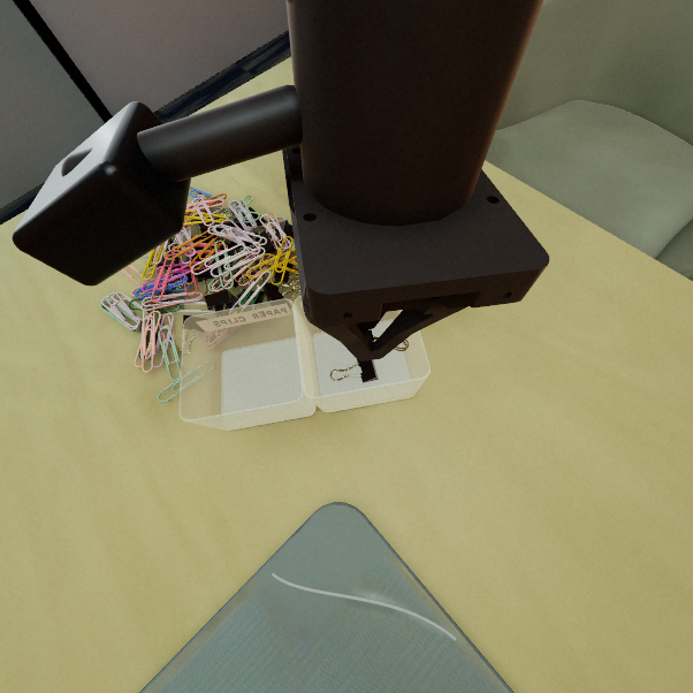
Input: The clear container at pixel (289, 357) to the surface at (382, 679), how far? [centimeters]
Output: 19.7 centimeters
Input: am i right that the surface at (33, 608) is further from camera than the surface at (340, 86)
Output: yes
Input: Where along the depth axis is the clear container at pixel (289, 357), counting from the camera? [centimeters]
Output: 25.1 centimeters
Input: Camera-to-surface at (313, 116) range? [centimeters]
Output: 7.9 centimeters
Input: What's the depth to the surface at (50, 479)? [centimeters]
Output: 23.1 centimeters
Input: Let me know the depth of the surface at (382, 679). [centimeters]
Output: 17.6 centimeters
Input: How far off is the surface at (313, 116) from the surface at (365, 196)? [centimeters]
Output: 2.2 centimeters
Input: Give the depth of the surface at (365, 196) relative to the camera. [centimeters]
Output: 8.6 centimeters
